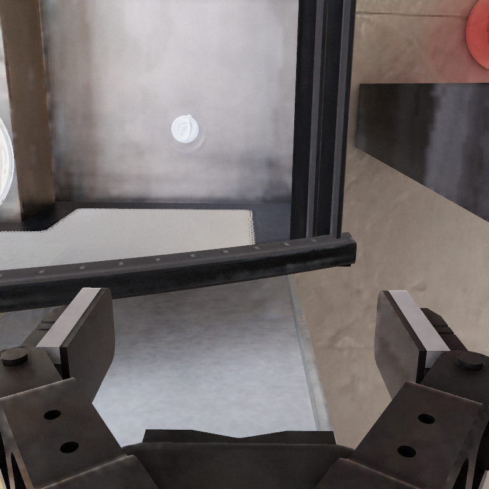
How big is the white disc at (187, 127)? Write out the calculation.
Actual size ≈ 3.0 cm
Opposite edges: (172, 133), (197, 124)
Apparent size = sqrt((197 - 172)^2 + (133 - 124)^2) = 27 px
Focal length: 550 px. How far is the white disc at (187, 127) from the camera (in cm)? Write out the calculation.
Depth = focal length * actual size / apparent size = 550 * 3.0 / 27 = 61.1 cm
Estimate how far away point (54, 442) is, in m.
0.077
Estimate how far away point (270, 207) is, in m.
0.621
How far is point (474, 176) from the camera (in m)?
0.614
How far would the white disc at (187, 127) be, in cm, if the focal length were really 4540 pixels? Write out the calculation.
Depth = focal length * actual size / apparent size = 4540 * 3.0 / 27 = 504.4 cm
